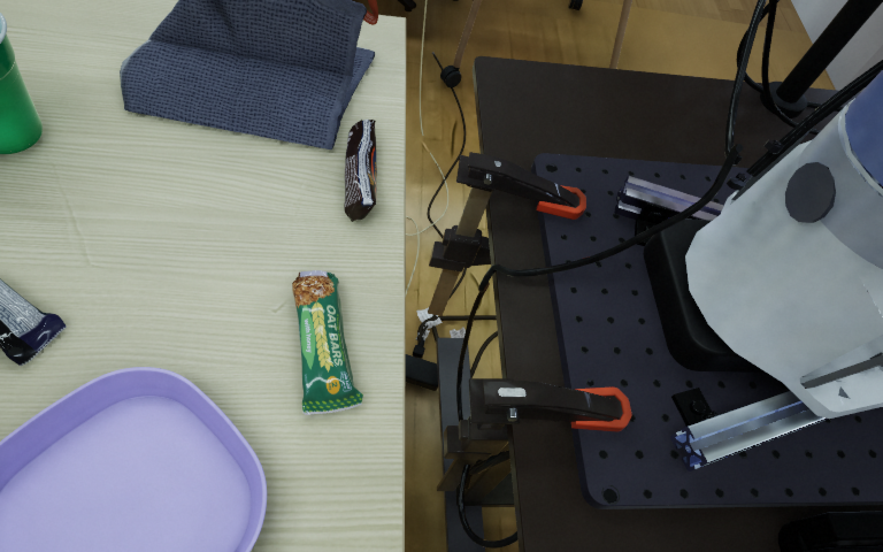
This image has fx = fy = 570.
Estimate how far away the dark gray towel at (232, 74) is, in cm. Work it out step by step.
Actual size ≈ 26.4 cm
Edges: (119, 74), (364, 74)
Apparent size = 364 − 119 = 245 px
Depth = focal length × actual size / apparent size = 570 × 26.4 / 245 = 61.4 cm
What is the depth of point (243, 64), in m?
0.624
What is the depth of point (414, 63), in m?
1.794
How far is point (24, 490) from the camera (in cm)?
41.0
